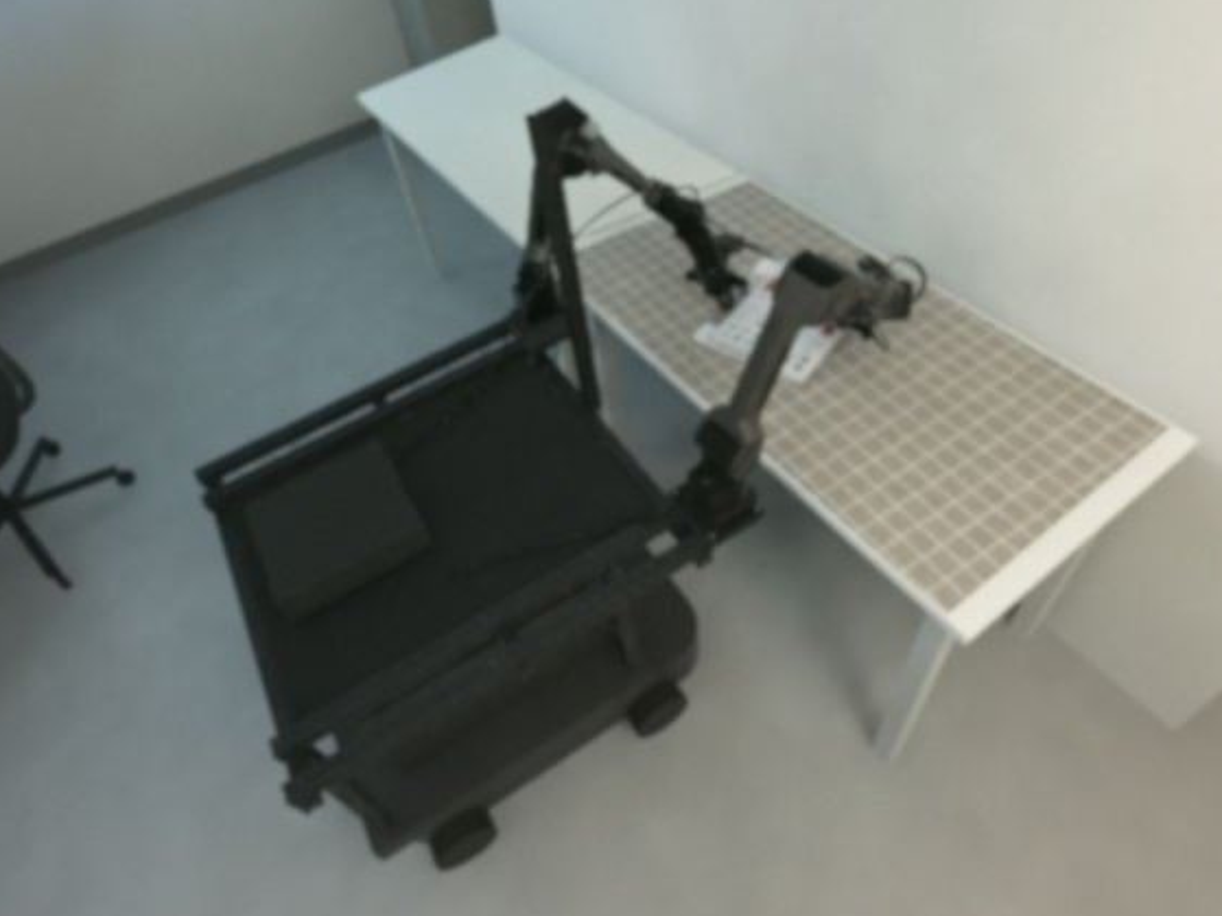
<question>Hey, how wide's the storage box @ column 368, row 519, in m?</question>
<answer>0.26 metres</answer>
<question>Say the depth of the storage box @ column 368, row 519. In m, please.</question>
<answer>1.36 metres</answer>
